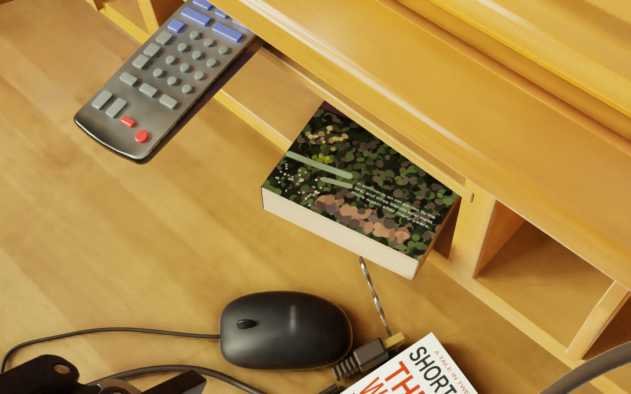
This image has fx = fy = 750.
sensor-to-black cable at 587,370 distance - 23.6 centimeters
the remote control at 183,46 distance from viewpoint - 39.8 centimeters
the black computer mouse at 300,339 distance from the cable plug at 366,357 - 5.0 centimeters
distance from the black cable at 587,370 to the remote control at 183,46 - 26.2 centimeters
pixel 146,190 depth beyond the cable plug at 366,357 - 11.2 centimeters
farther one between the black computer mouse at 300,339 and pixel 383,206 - the black computer mouse at 300,339
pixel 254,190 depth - 65.3 centimeters
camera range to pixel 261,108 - 49.9 centimeters
